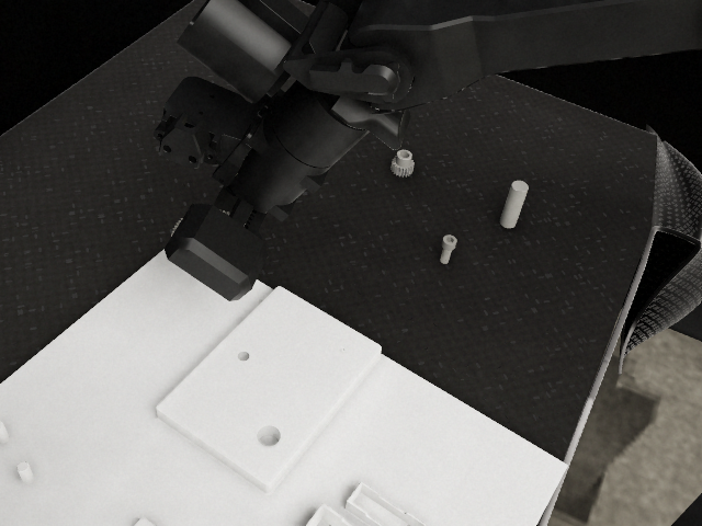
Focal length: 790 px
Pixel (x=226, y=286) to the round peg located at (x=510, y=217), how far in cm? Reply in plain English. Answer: The real-world distance between pixel (x=226, y=286) and the round peg located at (x=510, y=217) is approximately 33.5 centimetres.
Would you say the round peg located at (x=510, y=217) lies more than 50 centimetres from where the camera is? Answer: yes
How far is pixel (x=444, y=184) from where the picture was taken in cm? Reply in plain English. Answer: The estimated depth of pixel (x=444, y=184) from the camera is 80.5 centimetres.
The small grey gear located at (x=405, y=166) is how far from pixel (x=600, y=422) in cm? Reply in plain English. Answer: The vector from pixel (x=600, y=422) to the small grey gear located at (x=405, y=166) has a length of 97.7 centimetres.
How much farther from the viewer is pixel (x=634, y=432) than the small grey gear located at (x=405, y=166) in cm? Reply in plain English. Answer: The range offset of pixel (x=634, y=432) beyond the small grey gear located at (x=405, y=166) is 76.0 centimetres.
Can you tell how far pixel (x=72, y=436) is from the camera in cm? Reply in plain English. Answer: The depth of pixel (x=72, y=436) is 57.3 centimetres.
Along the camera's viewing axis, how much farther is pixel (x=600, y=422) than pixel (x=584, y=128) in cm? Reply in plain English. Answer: How much farther pixel (x=600, y=422) is than pixel (x=584, y=128) from the camera: 67.6 centimetres.
